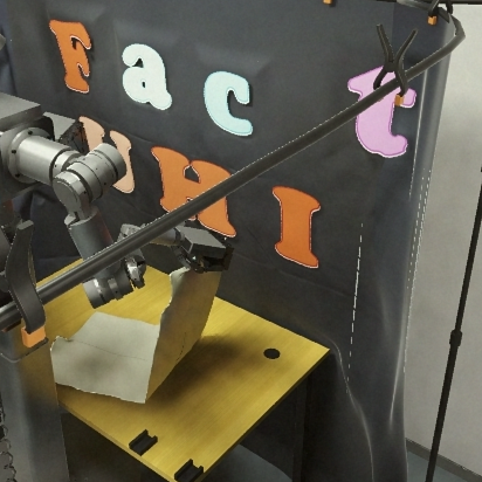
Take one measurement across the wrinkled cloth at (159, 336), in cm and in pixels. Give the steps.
Actual size ≈ 55.7 cm
Edges: (66, 384), (210, 310)
Size in pixels = √((210 - 66)² + (384 - 310)²) = 162 px
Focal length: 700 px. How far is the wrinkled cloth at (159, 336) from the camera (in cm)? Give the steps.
Depth = focal length × actual size / size in pixels = 700 × 55.7 / 162 = 240.7 cm
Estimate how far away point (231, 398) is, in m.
2.317
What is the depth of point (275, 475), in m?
2.965
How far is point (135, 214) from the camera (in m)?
2.876
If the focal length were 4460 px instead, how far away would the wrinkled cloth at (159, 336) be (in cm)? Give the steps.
Depth = focal length × actual size / size in pixels = 4460 × 55.7 / 162 = 1533.5 cm
